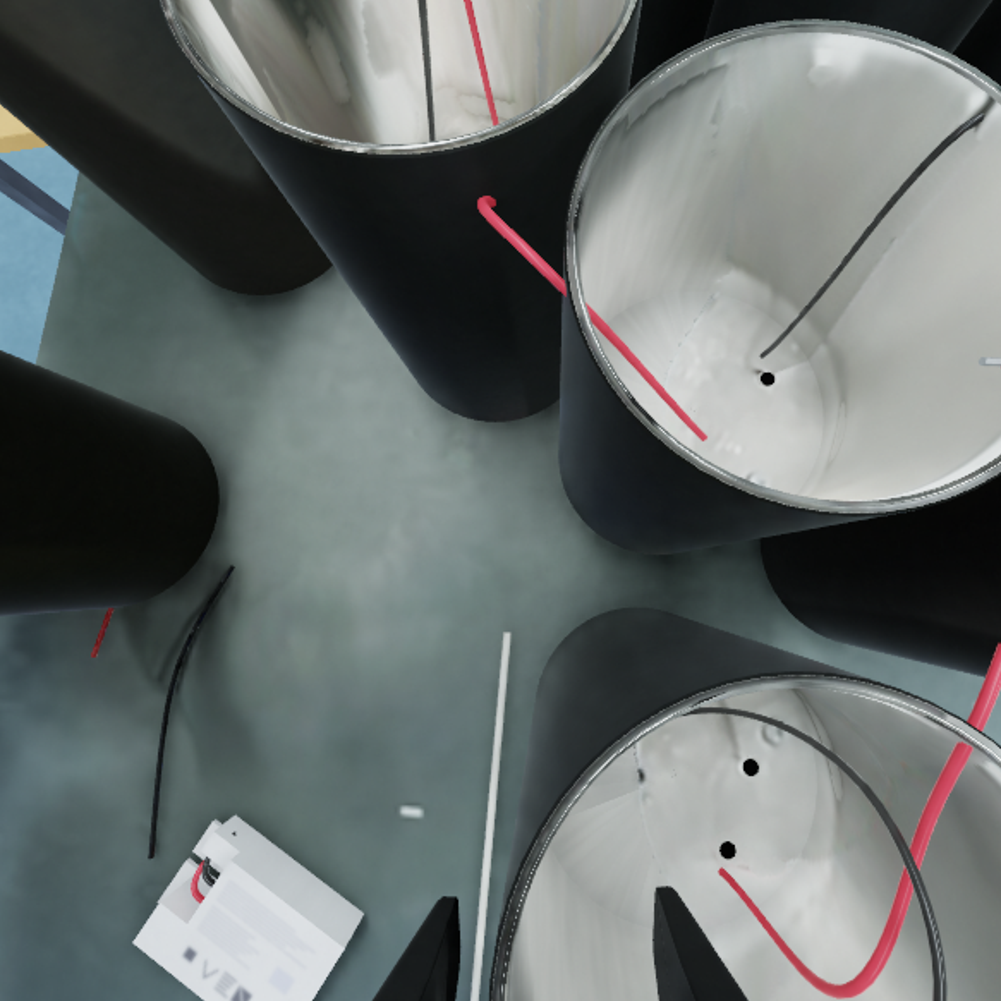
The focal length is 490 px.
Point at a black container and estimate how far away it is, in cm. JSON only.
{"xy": [792, 316], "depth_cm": 16.9}
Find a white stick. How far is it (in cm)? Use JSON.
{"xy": [505, 665], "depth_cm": 22.3}
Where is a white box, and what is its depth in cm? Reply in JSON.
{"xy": [273, 965], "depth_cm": 19.1}
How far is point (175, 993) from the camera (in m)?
0.208
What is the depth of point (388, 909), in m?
0.213
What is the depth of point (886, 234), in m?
0.124
